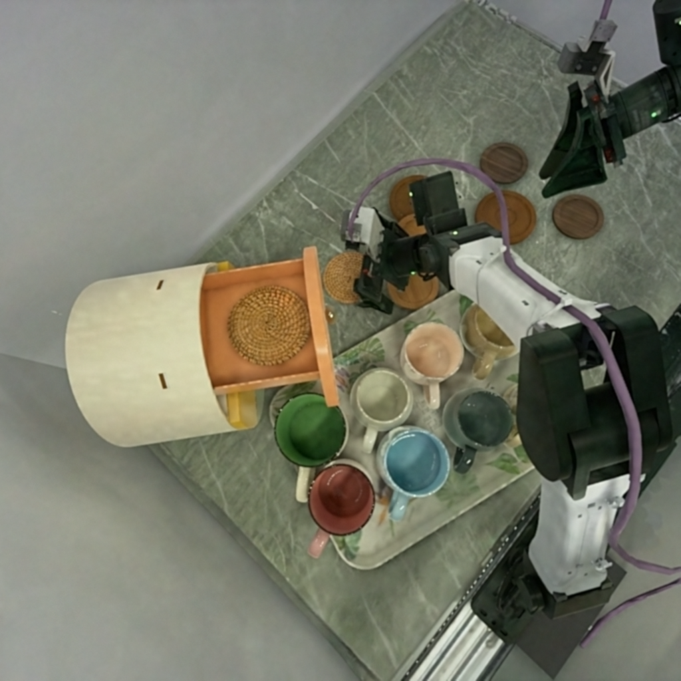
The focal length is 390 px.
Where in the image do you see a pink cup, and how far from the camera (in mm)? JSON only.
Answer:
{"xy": [435, 356], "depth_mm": 661}

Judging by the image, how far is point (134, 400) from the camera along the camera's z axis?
0.449 meters

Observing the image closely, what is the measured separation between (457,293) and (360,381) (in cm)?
25.0

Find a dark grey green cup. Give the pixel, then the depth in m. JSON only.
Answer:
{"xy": [472, 417], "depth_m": 0.633}

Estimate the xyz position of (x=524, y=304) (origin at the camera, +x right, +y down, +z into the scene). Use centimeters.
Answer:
(15.8, -3.1, 33.5)

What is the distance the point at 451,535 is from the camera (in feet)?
1.988

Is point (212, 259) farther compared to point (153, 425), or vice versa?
point (212, 259)

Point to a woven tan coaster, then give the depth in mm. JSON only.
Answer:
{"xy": [266, 316], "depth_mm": 512}

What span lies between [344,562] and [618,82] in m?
1.069

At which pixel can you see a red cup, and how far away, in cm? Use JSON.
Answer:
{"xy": [338, 485], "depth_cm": 61.8}

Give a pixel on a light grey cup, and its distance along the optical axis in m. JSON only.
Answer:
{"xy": [371, 400], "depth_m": 0.648}

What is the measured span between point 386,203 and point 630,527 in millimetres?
672

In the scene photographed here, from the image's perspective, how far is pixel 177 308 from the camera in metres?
0.449

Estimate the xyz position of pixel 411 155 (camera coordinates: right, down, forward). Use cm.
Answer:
(14.1, -36.9, 77.5)

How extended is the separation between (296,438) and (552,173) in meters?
0.569

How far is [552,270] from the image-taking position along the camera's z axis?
703mm

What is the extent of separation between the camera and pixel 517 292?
35.1cm

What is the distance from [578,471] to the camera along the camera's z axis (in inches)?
11.87

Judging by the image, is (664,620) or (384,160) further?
(384,160)

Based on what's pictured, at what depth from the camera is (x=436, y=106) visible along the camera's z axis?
801mm

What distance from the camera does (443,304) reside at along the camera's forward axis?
0.684m

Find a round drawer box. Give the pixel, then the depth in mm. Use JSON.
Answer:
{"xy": [177, 358], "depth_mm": 439}

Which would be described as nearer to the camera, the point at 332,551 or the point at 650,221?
the point at 332,551
